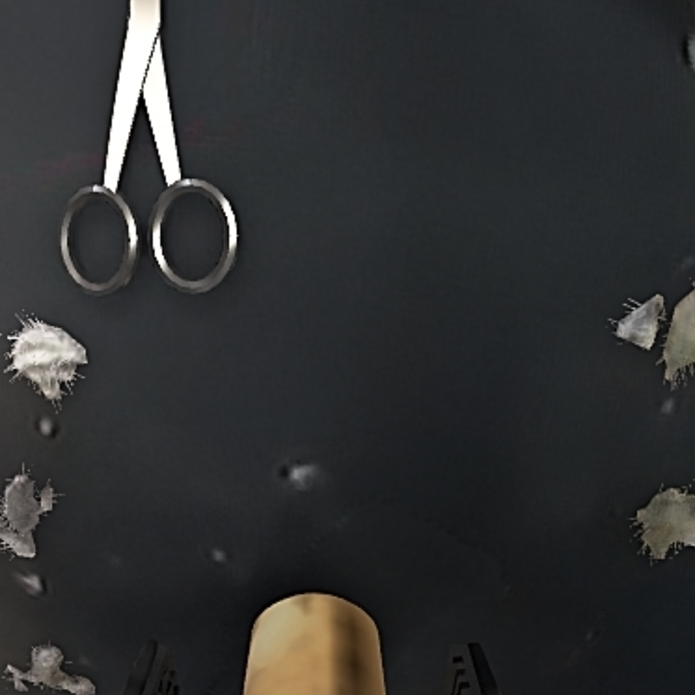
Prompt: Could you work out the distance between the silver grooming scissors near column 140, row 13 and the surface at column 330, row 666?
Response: 17.6 cm.

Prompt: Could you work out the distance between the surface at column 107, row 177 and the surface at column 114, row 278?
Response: 2.6 cm.

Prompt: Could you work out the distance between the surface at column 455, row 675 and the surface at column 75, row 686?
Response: 15.5 cm.

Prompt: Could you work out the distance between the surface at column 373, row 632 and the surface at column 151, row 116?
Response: 16.1 cm.

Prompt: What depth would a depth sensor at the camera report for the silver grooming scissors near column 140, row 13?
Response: 12.1 cm.

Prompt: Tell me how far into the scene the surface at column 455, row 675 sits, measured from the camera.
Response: 11.0 cm.

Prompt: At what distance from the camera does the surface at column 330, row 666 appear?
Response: 13.6 cm.

